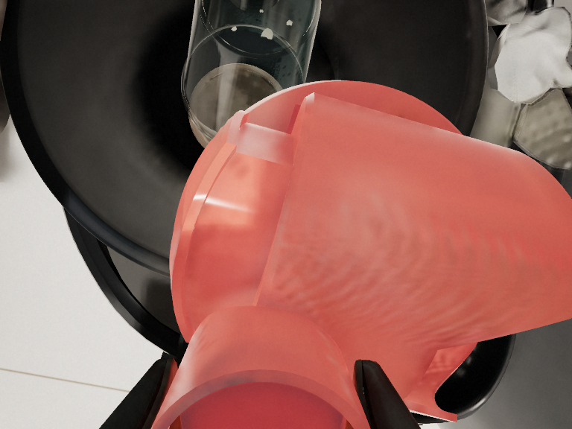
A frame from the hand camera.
> Judging by depth only, is point column 226, row 357 nearer to the viewer than point column 321, row 57?
yes
> How much distance lies between point column 48, row 99 and point column 321, row 57, point to point (cm)?
roughly 30 cm
> Could you check if point column 553, row 403 is closer to the camera than 40 cm?
no
> How far into the scene is point column 351, row 114, counting from the camera (cm)?
roughly 12 cm
